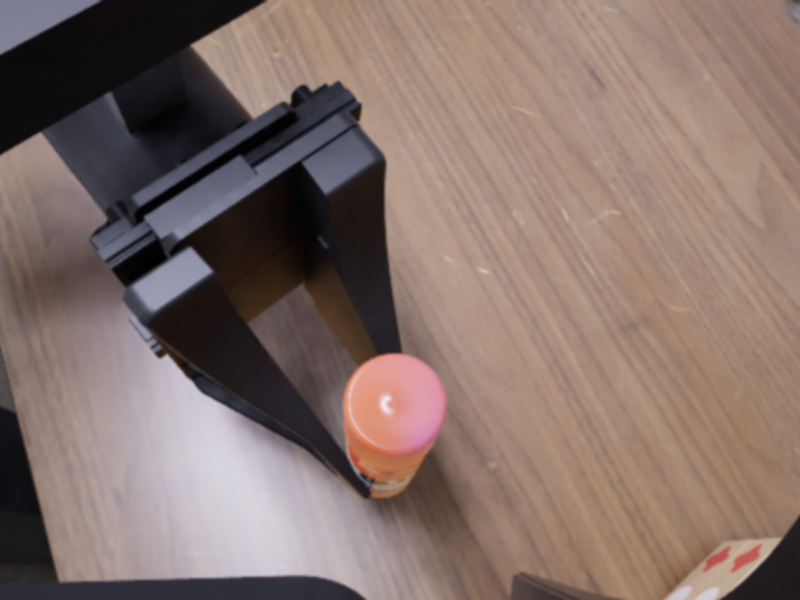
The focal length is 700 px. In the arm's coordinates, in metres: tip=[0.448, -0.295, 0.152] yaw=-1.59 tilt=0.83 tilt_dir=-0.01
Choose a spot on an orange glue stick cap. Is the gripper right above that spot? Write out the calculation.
Orange glue stick cap: pixel (413, 405)
Going straight down, the gripper lands at: (368, 580)
Gap right in the picture: about 0.013 m
Gap up in the picture: about 0.044 m
Picture right, in the arm's axes = (cos(yaw), sin(yaw)) = (cos(-1.59), sin(-1.59)) = (-0.019, -1.000)
Picture up, in the arm's axes = (-sin(yaw), cos(yaw)) = (1.000, -0.019)
Move = gap right * picture right + gap up * picture up = 0.013 * (-0.019, -1.000) + 0.044 * (1.000, -0.019) = (0.044, -0.014) m
Target = tip + move = (0.448, -0.295) + (0.044, -0.014) = (0.492, -0.309) m
Length of the move = sqrt(0.044^2 + (-0.014)^2) = 0.046 m
Lined up (within 0.02 m)? 0.046 >= 0.02, so no
